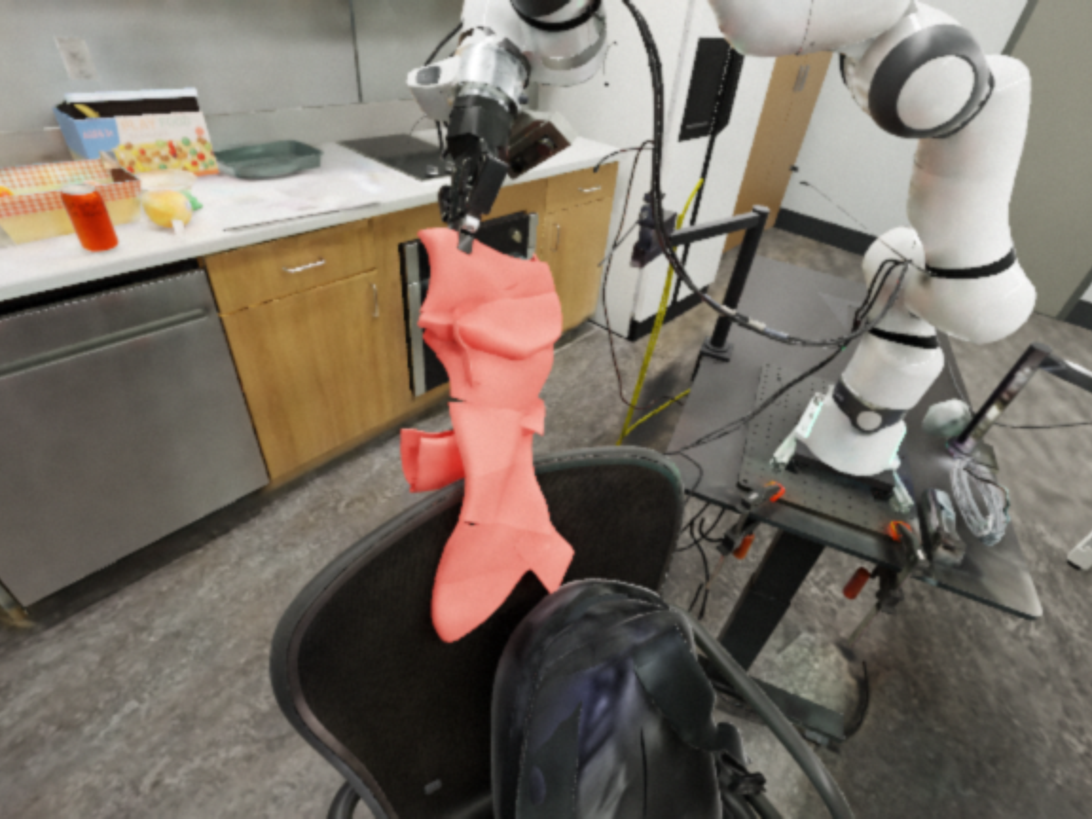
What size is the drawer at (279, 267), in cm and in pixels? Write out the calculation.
Actual size ≈ 45.2 cm
Edge pixels: (208, 285), (373, 244)
Apparent size = √((373 - 208)² + (285 - 244)²) = 170 px
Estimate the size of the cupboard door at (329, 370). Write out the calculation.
Actual size ≈ 45.6 cm
Edge pixels: (242, 398), (386, 353)
Apparent size = √((386 - 242)² + (398 - 353)²) = 151 px
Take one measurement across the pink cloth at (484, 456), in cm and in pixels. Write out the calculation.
Actual size ≈ 42.9 cm
Edge pixels: (473, 244), (493, 612)
Apparent size = √((493 - 473)² + (612 - 244)²) = 369 px
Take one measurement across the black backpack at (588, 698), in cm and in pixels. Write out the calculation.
Actual size ≈ 26.9 cm
Edge pixels: (493, 698), (716, 698)
Apparent size = 716 - 493 = 223 px
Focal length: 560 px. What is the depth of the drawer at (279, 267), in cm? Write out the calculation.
Distance from the camera = focal length × actual size / apparent size = 560 × 45.2 / 170 = 148.9 cm
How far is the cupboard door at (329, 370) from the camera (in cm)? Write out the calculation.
Distance from the camera = focal length × actual size / apparent size = 560 × 45.6 / 151 = 169.1 cm
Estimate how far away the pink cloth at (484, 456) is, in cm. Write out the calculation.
Distance from the camera = focal length × actual size / apparent size = 560 × 42.9 / 369 = 65.1 cm
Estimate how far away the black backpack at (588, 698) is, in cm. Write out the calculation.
Distance from the camera = focal length × actual size / apparent size = 560 × 26.9 / 223 = 67.6 cm
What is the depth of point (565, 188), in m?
2.172
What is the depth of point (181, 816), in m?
1.144
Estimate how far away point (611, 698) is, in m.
0.632
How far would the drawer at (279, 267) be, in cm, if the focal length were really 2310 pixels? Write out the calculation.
Distance from the camera = focal length × actual size / apparent size = 2310 × 45.2 / 170 = 614.2 cm
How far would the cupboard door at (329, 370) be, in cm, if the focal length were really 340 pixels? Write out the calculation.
Distance from the camera = focal length × actual size / apparent size = 340 × 45.6 / 151 = 102.7 cm
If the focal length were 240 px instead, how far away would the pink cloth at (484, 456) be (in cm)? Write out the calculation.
Distance from the camera = focal length × actual size / apparent size = 240 × 42.9 / 369 = 27.9 cm
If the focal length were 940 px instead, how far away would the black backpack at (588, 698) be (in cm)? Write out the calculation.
Distance from the camera = focal length × actual size / apparent size = 940 × 26.9 / 223 = 113.4 cm
